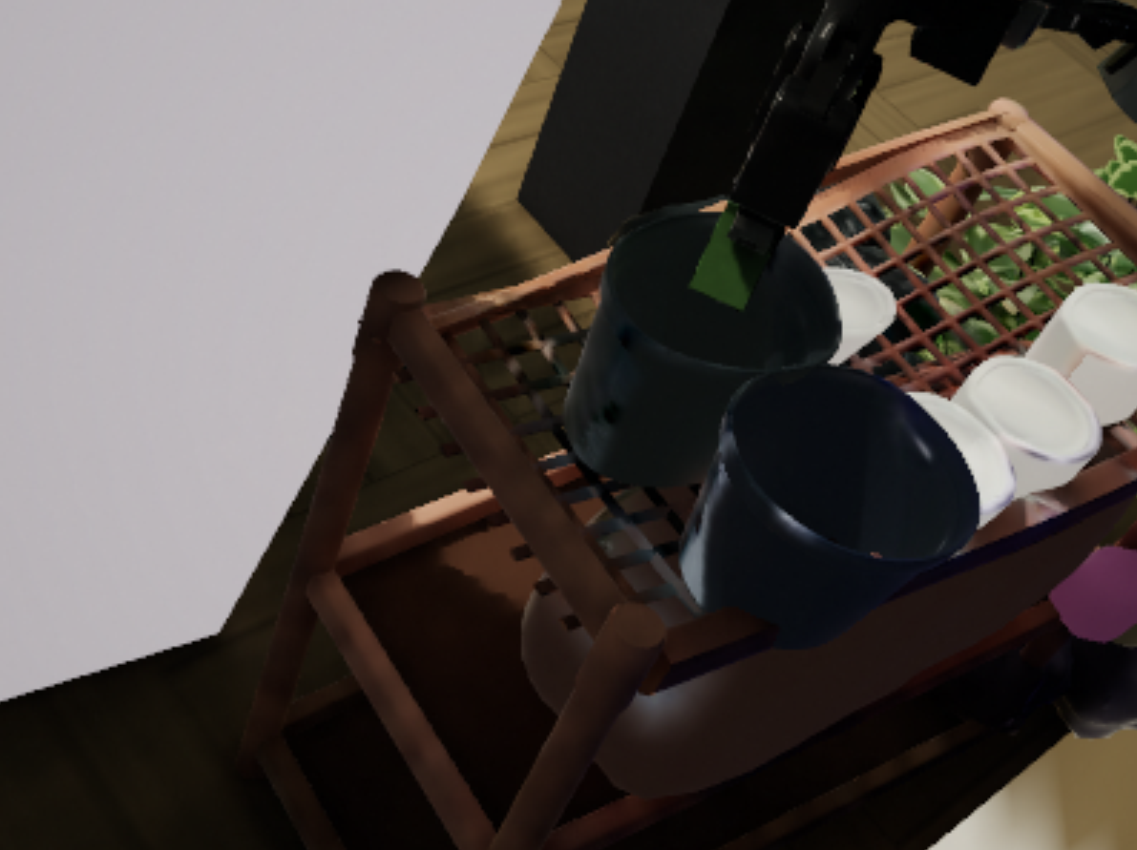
The camera's distance to the white pot located at [1049, 425] comes out to 65.0 cm.
The dark pot located at [900, 476] is approximately 10.7 cm in width.
The dark pot located at [900, 476] lies at roughly 58.4 cm from the camera.
